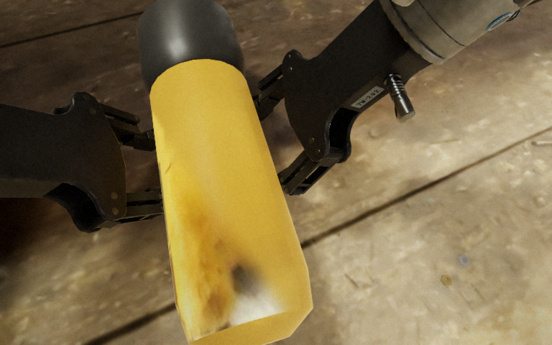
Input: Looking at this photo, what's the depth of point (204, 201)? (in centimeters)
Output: Somewhere near 20 cm.
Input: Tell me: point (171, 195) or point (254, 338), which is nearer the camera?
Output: It's point (254, 338).
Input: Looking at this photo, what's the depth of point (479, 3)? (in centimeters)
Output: Its depth is about 15 cm.
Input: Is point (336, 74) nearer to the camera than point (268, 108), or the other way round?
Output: Point (336, 74) is closest.
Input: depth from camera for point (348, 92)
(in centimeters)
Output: Point (348, 92) sits about 21 cm away.
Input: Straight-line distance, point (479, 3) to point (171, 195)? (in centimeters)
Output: Somewhere around 19 cm.
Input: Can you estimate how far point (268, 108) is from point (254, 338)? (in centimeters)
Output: About 18 cm, straight-line.
